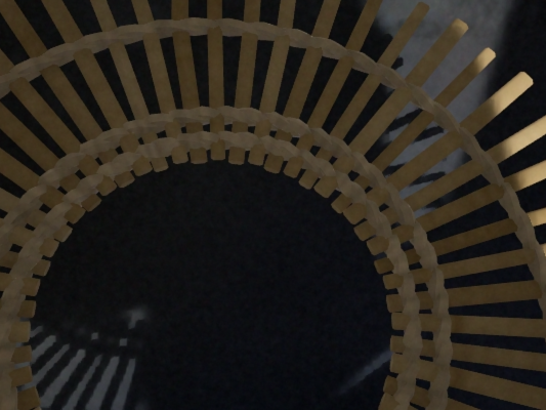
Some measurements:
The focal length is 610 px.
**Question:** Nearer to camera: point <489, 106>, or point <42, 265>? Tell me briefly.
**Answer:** Between point <489, 106> and point <42, 265>, the one closer to the camera is point <42, 265>.

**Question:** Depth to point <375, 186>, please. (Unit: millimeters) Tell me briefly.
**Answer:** The estimated depth of point <375, 186> from the camera is 170 mm.

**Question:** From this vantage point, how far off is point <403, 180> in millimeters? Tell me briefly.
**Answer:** Relative to the camera, point <403, 180> sits at a depth of 171 mm.

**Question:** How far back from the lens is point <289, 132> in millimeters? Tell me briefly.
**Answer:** Seen from the camera, point <289, 132> lies at a depth of 173 mm.

